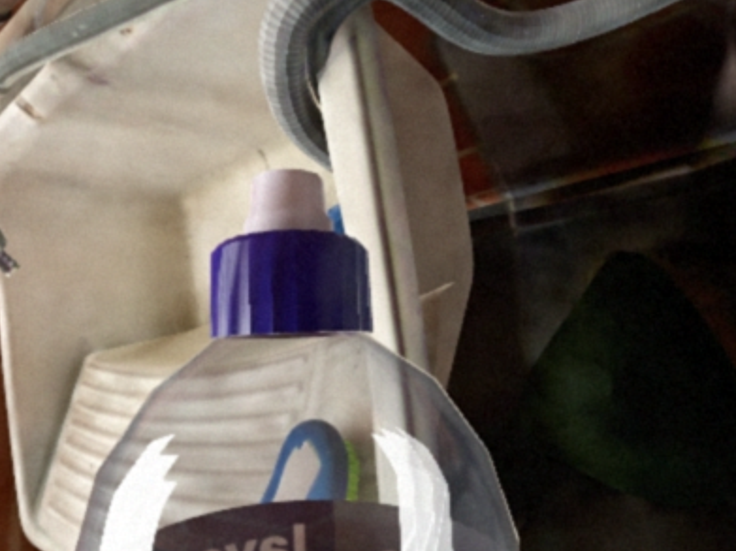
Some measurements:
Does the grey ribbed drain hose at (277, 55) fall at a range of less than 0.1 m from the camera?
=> nope
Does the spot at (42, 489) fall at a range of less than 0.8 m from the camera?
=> yep
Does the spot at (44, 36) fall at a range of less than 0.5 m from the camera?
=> yep
